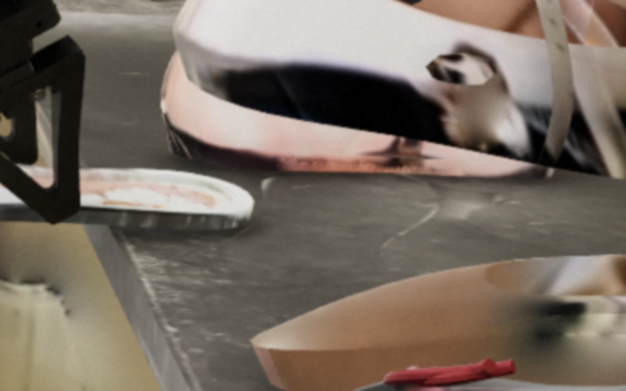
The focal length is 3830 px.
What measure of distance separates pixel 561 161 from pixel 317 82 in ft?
0.306

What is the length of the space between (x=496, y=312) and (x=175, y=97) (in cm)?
39.4

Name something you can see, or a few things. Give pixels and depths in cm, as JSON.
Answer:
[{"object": "flat shoe", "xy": [367, 67], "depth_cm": 135.6}]

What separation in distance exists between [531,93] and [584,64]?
2.2 cm

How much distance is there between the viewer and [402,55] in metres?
1.355

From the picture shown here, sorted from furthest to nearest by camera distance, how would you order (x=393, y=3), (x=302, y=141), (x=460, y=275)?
(x=302, y=141) → (x=460, y=275) → (x=393, y=3)

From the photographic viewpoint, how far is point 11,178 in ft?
5.192

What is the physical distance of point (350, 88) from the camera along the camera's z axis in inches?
53.50

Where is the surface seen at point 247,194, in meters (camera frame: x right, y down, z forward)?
(-0.028, 0.000, 1.663)

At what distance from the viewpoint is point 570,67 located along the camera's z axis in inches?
52.69

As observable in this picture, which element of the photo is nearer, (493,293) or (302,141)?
(493,293)

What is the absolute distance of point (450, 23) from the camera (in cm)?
135.2

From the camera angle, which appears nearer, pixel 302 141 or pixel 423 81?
pixel 423 81

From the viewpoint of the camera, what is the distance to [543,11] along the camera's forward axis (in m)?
1.338

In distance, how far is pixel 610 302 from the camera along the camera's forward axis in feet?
4.633

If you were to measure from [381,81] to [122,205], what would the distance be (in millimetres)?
286

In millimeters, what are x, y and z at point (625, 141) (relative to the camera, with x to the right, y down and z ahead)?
(112, -19, 1371)

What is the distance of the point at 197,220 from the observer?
1.627 metres
